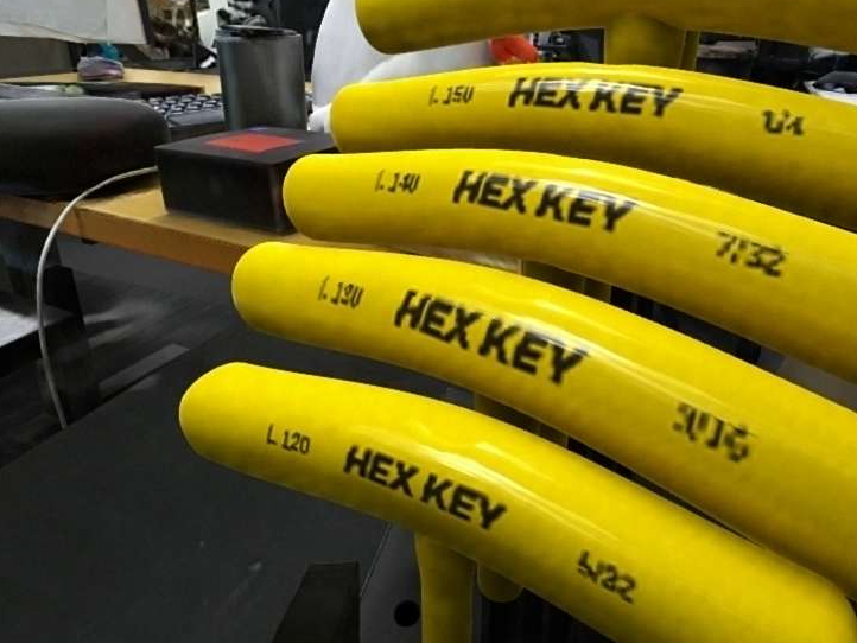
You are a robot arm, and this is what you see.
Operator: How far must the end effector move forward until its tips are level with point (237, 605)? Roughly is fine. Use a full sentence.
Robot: The along-axis distance from the fingertips to point (237, 605) works out to 11 centimeters.
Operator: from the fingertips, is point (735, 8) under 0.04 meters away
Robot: Nope.
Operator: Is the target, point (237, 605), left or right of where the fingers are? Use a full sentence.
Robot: To line up with point (237, 605), the gripper must shift left.
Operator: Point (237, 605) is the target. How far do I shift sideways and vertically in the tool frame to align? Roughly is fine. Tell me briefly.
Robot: You'd move 7 centimeters left and 6 centimeters down.
